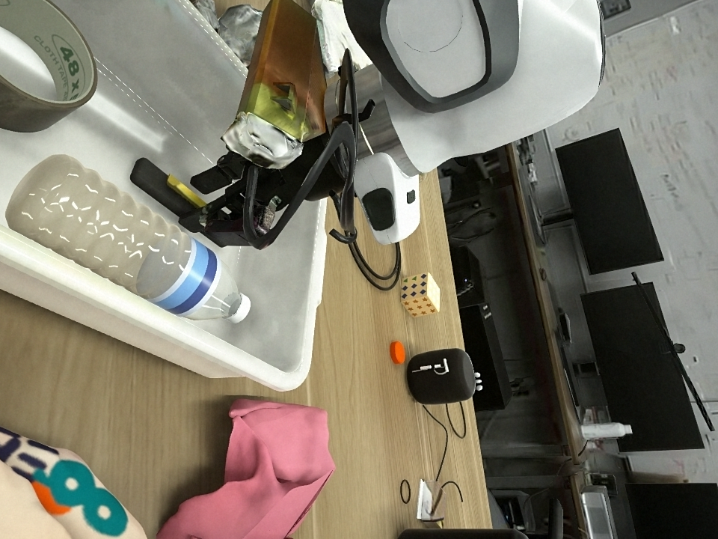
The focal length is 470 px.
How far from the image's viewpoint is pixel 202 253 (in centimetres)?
37.0

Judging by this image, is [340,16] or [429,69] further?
[340,16]

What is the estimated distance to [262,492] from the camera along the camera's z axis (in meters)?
0.369

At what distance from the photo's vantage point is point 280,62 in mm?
299

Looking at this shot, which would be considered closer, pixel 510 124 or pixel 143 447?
pixel 510 124

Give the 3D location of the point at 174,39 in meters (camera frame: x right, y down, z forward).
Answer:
(-0.155, -0.194, 0.391)

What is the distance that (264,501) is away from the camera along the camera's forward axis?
1.195ft

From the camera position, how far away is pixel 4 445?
0.793 ft

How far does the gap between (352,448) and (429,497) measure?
0.223 metres

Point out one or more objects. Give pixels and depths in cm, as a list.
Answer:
- pink cloth [294, 443]: 41.7 cm
- grey duct tape roll [76, 79]: 34.5 cm
- patterned cube [412, 292]: 87.1 cm
- small black round speaker [449, 376]: 77.3 cm

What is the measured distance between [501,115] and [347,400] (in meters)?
0.446

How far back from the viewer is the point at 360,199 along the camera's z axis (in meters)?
0.348

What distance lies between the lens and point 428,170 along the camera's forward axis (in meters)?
0.349

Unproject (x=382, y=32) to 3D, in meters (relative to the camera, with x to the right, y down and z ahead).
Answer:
(0.012, -0.123, 0.244)

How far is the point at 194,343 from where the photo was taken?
30.0 centimetres

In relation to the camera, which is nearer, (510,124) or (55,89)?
(510,124)

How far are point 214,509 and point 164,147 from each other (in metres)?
0.322

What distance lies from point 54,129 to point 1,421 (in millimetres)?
211
